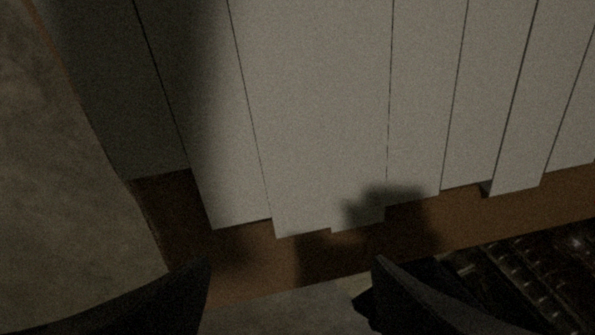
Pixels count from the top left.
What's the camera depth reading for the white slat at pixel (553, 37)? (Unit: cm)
I'd say 21.1 centimeters.
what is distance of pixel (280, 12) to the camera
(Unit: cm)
It's roughly 17.8 centimeters from the lens.
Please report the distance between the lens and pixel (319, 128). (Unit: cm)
Depth: 22.0 centimeters.
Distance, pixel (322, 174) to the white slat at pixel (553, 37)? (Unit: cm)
About 16.3 centimeters, straight-line.
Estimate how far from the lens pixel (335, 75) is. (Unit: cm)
The camera is 20.2 centimeters from pixel (335, 75).
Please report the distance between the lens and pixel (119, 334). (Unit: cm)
Roughly 7.9 centimeters.
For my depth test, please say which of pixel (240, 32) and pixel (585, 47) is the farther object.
The farther one is pixel (585, 47).
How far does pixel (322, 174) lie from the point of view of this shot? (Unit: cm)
The depth is 24.0 centimeters.
